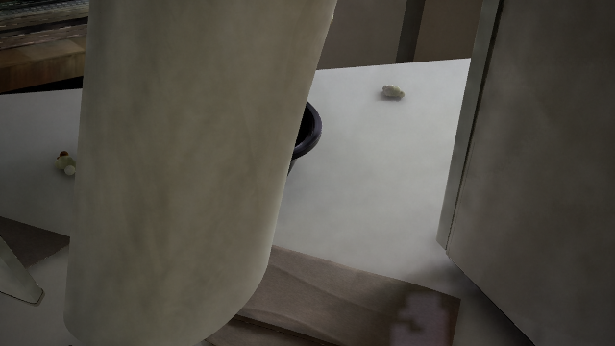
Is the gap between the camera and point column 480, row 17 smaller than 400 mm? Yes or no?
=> no
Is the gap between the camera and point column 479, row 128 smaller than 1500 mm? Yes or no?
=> yes
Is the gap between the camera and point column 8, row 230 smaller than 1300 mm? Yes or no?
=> yes
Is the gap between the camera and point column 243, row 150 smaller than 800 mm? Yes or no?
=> yes
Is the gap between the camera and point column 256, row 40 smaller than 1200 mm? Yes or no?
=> yes
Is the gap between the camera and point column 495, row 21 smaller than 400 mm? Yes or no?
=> no
